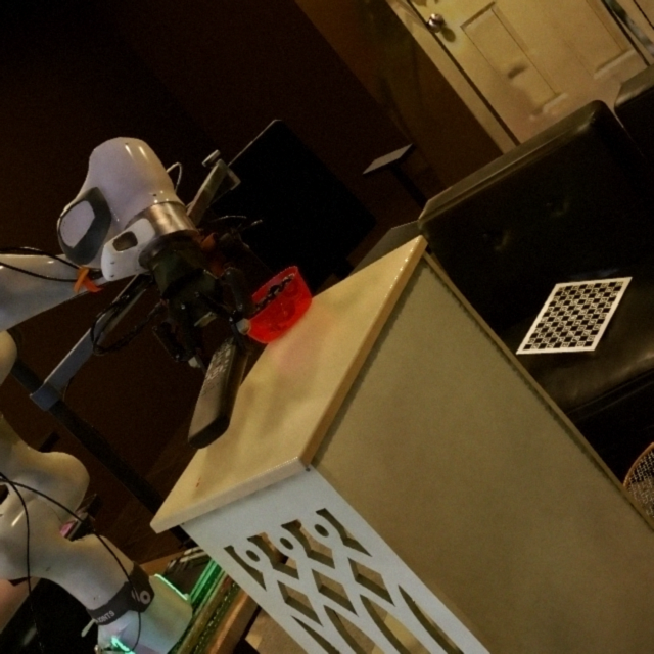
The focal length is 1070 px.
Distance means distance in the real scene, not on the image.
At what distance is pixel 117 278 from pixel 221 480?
346mm

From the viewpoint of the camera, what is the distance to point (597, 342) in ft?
8.06

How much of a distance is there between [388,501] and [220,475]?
0.19 m

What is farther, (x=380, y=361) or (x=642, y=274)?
(x=642, y=274)

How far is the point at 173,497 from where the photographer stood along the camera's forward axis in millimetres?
1239

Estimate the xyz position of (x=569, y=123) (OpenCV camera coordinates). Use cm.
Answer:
(60.5, -50.8, 266.6)

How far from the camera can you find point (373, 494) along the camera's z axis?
1.12m

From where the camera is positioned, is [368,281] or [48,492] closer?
[368,281]

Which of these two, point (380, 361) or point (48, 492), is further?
point (48, 492)

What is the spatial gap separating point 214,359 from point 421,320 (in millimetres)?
259

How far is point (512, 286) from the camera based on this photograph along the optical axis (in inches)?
112.90

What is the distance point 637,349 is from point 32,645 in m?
1.39

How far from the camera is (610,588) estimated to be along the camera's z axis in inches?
53.67

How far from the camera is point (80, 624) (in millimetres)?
2058

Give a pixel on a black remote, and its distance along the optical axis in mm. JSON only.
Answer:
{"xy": [201, 429], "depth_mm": 1165}

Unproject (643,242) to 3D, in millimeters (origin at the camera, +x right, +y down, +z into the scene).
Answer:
(783, -209, 2650)

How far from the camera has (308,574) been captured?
1190 millimetres

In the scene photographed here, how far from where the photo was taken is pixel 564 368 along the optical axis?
252.9 centimetres
